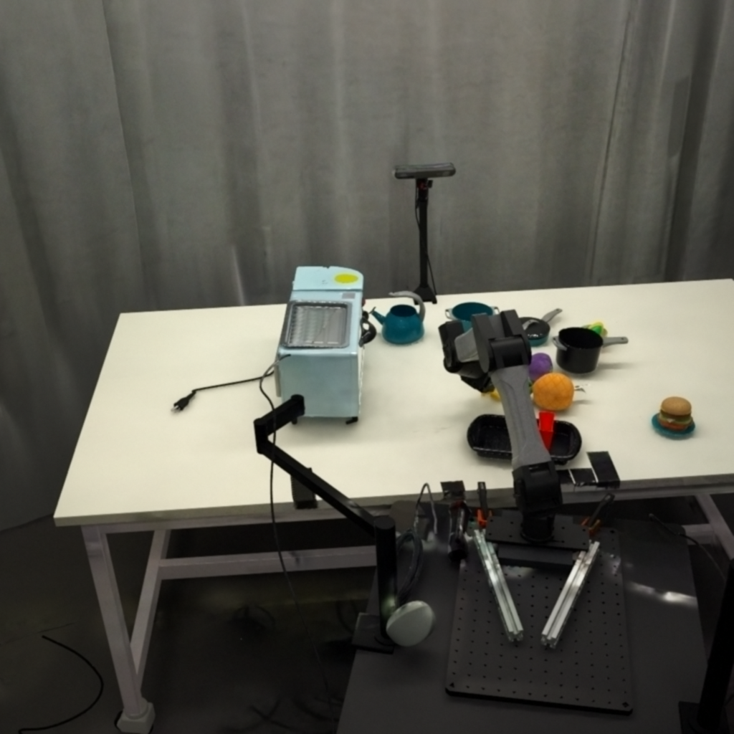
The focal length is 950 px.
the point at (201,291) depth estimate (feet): 9.7
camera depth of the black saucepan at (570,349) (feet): 7.8
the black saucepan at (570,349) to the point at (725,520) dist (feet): 3.7
